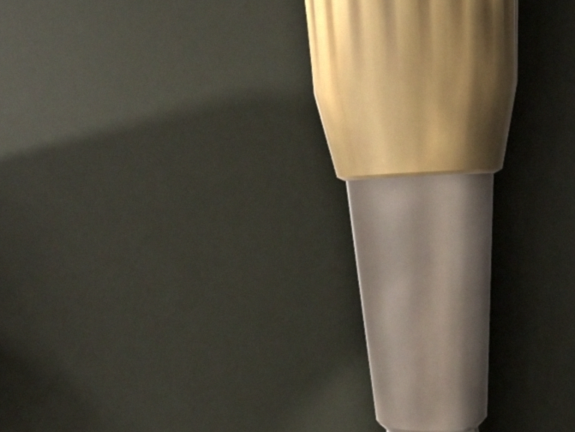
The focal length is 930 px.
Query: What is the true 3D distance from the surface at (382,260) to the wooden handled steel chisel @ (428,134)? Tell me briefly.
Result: roughly 1.6 centimetres
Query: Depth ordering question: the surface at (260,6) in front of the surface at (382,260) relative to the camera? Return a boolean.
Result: False
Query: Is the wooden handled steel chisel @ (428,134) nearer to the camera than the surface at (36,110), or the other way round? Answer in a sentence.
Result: That would be the wooden handled steel chisel @ (428,134).
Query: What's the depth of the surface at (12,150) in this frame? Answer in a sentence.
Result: It's roughly 13.2 centimetres from the lens.
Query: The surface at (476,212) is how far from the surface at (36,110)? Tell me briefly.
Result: Around 6.3 centimetres.
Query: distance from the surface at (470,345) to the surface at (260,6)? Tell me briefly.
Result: Somewhere around 5.6 centimetres.
